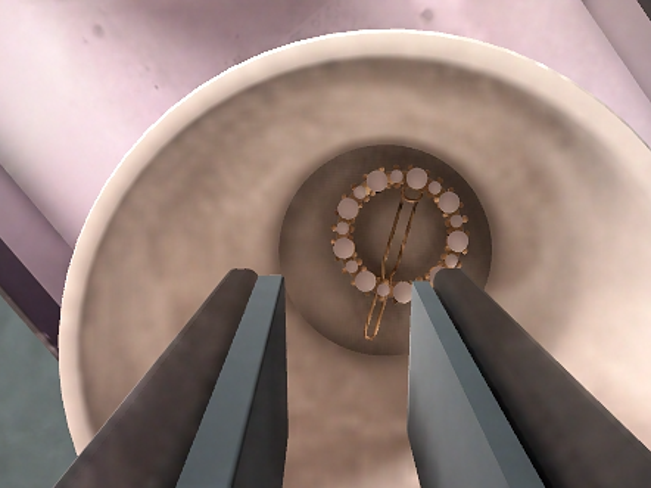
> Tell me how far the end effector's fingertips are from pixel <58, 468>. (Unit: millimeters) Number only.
173
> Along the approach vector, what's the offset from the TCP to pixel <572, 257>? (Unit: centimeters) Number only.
2.8
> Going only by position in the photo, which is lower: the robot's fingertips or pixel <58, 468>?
pixel <58, 468>
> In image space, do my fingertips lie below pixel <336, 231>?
yes
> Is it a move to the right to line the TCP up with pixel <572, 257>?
yes
